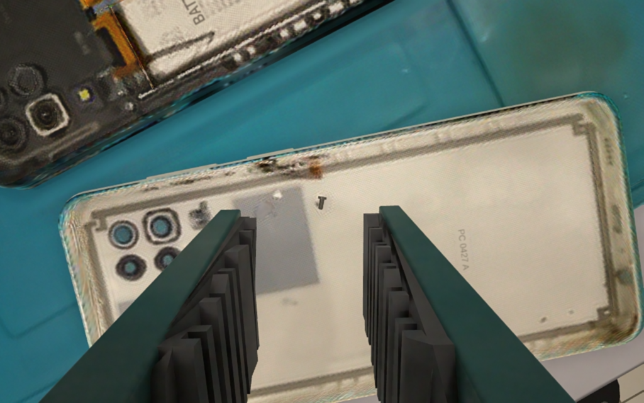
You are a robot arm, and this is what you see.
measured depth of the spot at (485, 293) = 126 millimetres
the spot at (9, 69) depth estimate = 110 millimetres
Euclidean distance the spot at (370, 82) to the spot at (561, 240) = 78 millimetres
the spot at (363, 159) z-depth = 121 millimetres
